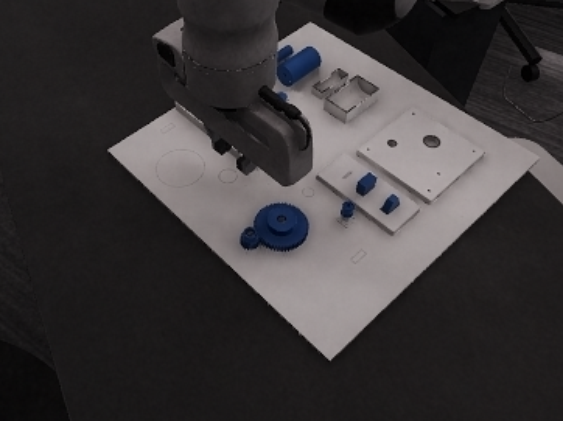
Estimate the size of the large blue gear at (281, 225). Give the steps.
True span ~ 6.0 cm
Opposite edges: (259, 236), (306, 215)
Span in the image = sqrt((306 - 259)**2 + (236 - 215)**2) = 51 px
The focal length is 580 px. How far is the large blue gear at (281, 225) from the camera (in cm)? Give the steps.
Depth = focal length * true span / span in the image = 580 * 6.0 / 51 = 68.2 cm
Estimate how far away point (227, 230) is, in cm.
67.1
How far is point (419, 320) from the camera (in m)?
0.600
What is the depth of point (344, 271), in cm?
63.2
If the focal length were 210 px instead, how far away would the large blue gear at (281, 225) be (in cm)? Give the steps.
Depth = focal length * true span / span in the image = 210 * 6.0 / 51 = 24.7 cm
